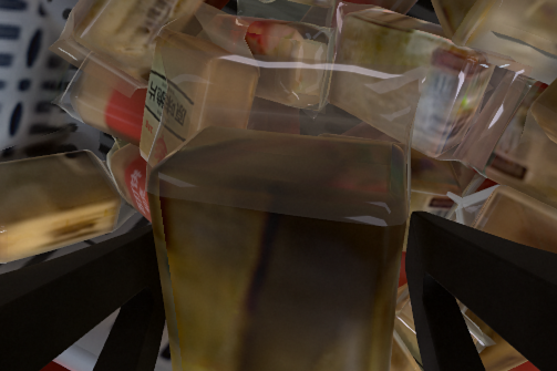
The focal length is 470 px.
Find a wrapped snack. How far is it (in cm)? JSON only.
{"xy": [261, 186], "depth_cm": 7.5}
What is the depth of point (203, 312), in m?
0.086
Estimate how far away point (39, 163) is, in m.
0.271
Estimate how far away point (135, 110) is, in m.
0.263
